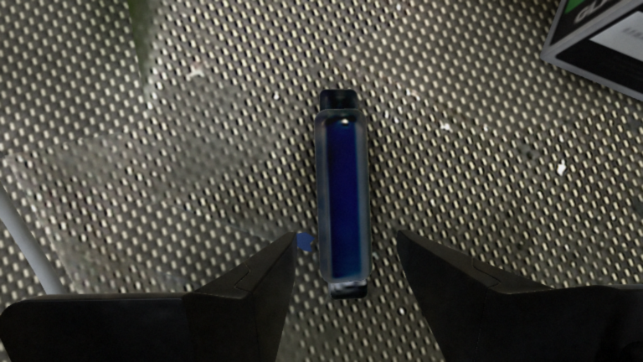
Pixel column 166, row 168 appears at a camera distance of 13.0 cm.
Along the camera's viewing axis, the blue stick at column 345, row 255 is 11.5 cm out.
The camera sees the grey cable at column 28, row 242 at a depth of 9.9 cm.
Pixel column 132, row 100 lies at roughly 13.2 cm from the camera.
